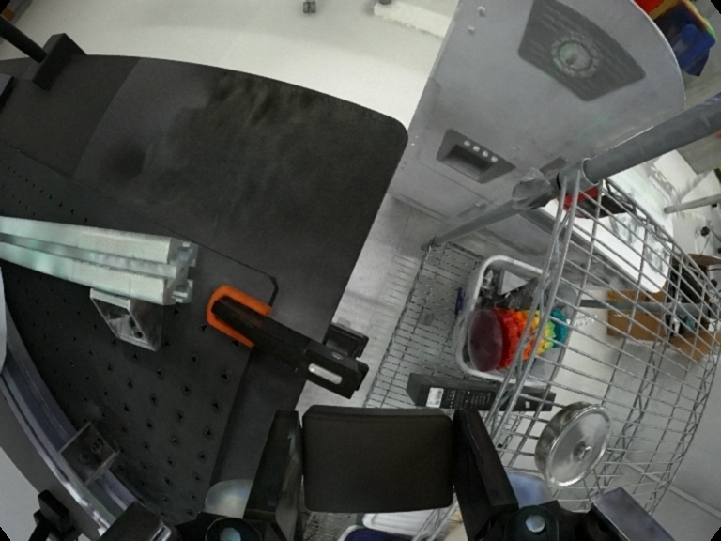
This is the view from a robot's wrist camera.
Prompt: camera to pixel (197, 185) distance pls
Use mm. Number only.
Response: 205

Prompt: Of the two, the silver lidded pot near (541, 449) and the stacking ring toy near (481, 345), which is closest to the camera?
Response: silver lidded pot

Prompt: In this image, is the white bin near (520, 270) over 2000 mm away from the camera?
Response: Nope

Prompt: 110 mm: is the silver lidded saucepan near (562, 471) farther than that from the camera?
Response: Yep

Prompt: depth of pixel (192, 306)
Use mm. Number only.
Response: 186

